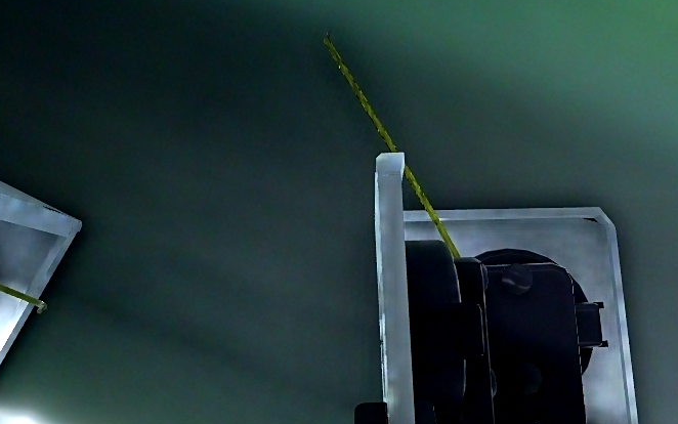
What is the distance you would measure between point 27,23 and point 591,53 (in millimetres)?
219

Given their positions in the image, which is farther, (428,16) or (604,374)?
(428,16)

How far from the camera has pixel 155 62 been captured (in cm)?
26.4

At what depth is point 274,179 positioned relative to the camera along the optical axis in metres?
0.254

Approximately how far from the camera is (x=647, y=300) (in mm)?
240

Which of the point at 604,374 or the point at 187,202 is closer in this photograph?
the point at 604,374

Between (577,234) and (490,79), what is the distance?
0.066 m

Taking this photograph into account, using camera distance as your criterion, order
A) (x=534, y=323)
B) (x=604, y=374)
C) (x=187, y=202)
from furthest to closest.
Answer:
(x=187, y=202), (x=604, y=374), (x=534, y=323)

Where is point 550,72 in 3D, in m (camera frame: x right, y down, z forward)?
(0.080, -0.053, 0.256)

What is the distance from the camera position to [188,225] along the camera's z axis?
0.830ft

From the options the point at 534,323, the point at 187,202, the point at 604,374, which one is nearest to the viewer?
the point at 534,323

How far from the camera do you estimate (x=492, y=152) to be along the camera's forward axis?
252 mm

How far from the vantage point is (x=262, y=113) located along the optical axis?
0.259 meters

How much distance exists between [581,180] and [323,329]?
0.108m

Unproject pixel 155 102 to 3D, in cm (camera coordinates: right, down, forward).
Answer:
(-7.0, -4.2, 26.2)

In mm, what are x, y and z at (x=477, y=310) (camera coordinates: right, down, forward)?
(35, 25, 173)

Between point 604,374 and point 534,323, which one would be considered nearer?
point 534,323

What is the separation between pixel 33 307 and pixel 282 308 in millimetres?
89

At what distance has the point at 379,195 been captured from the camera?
0.162 m

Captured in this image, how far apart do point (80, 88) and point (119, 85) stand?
0.049ft

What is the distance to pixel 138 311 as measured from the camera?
0.816 ft

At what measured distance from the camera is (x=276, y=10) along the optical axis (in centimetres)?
26.5

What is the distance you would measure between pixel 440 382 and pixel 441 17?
0.147 m
